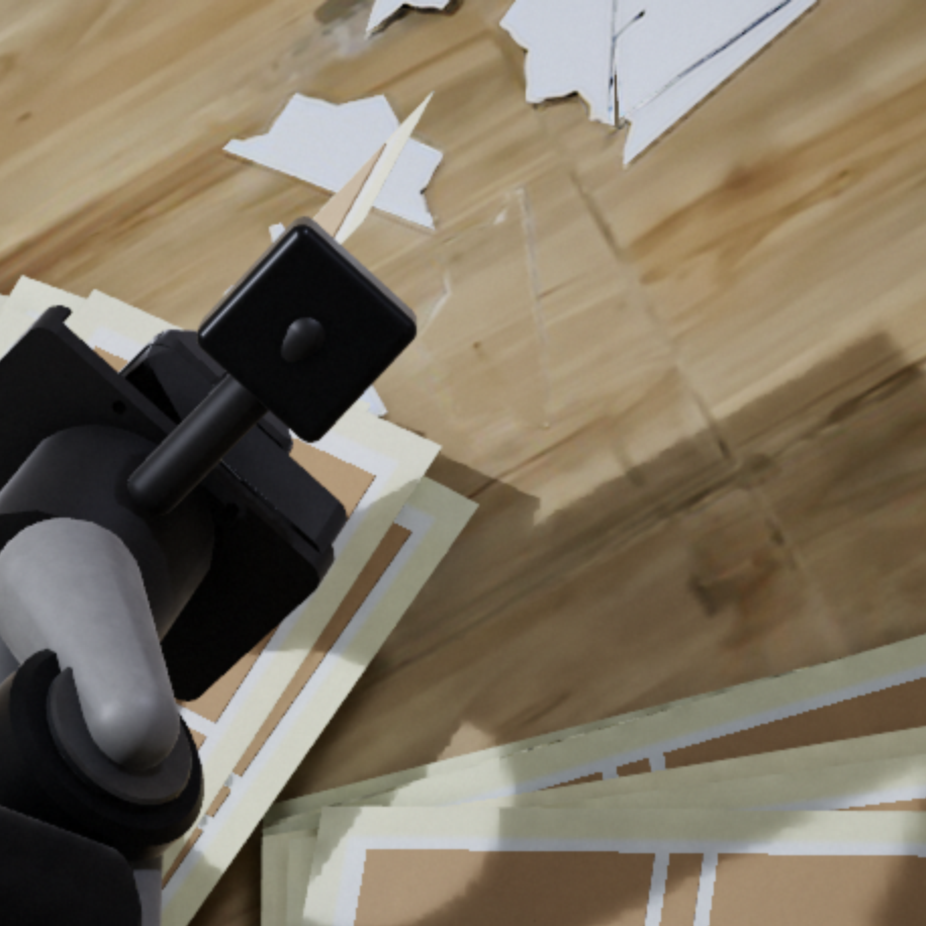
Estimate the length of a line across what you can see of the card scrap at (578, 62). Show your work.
Real size: about 3.5 cm
Endpoints: (523, 62), (614, 62)
Apparent size = 614 - 523 = 91 px
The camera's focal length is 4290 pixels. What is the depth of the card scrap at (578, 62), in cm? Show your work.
Depth = focal length * real size / apparent size = 4290 * 3.5 / 91 = 165.0 cm
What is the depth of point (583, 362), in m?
1.500
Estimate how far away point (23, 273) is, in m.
1.607
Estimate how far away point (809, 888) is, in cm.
136.2
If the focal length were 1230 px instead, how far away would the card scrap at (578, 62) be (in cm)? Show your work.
Depth = focal length * real size / apparent size = 1230 * 3.5 / 91 = 47.3 cm
